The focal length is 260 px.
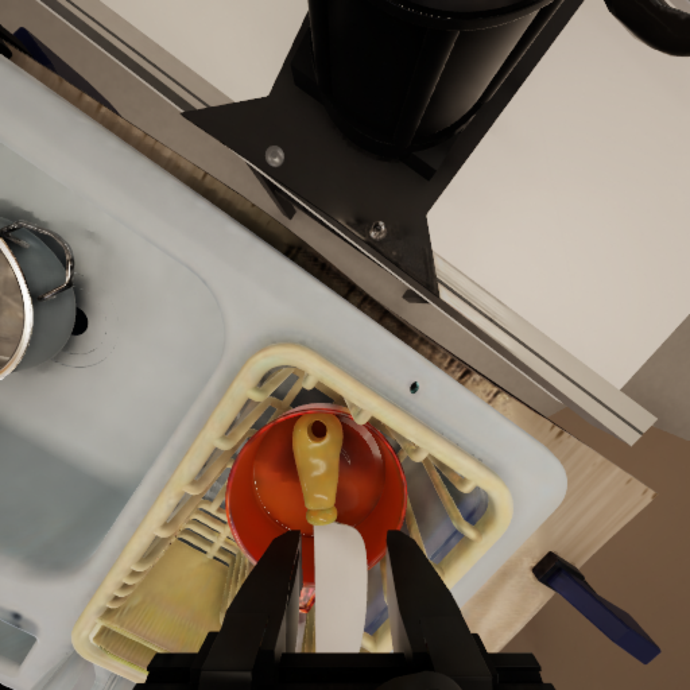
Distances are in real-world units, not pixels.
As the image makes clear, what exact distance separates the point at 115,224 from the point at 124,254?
1.7 cm

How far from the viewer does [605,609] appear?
199 millimetres

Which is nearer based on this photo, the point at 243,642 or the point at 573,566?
the point at 243,642

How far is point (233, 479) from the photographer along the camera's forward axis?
12.7cm

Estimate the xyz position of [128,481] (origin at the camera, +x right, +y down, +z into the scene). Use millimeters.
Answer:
(-148, 94, 177)

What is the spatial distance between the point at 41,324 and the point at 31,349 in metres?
0.016

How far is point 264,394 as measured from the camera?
4.02 inches

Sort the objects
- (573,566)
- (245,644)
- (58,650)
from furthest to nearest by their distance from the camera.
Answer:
(573,566) → (58,650) → (245,644)

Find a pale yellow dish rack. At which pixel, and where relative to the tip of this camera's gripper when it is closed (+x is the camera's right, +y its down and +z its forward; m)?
(200, 594), offset (-0.081, 0.051, 0.038)

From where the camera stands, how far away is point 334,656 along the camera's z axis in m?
0.067

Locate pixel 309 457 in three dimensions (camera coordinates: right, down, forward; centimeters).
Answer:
(-1.8, 5.8, 13.3)

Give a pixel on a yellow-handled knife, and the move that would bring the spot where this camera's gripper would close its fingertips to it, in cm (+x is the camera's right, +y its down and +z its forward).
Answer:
(342, 593), offset (-0.1, 3.2, 2.0)

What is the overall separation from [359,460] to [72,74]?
0.393 meters

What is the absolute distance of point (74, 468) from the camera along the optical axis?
169 mm

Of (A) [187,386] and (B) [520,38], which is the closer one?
(B) [520,38]

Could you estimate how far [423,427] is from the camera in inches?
4.08

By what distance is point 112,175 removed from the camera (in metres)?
0.092

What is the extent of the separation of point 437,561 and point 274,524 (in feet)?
0.295

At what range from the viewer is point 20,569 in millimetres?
125
